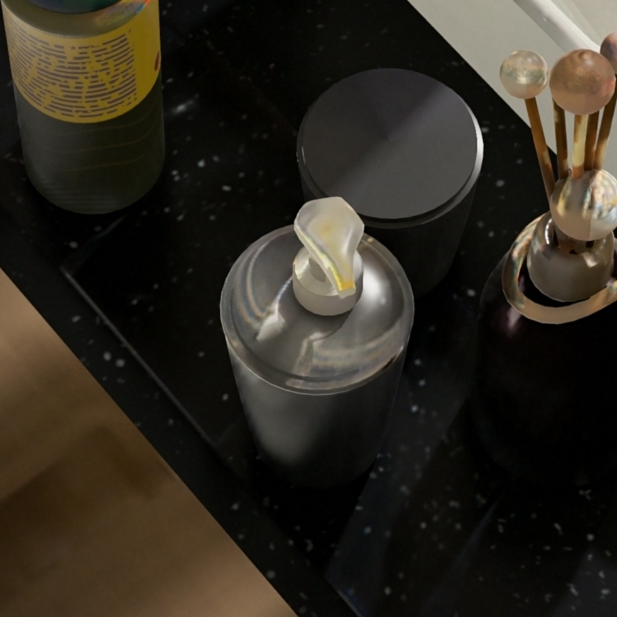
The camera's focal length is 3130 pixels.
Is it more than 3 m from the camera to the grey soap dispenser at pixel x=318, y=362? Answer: No.
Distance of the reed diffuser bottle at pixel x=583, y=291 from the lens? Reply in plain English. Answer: Roughly 1.27 m.
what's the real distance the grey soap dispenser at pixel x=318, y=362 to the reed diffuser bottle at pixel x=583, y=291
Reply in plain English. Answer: Estimated: 0.11 m.
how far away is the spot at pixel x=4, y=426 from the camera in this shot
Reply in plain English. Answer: It's roughly 2.29 m from the lens.
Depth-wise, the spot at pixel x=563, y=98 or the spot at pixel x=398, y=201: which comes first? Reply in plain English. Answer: It's the spot at pixel x=563, y=98.
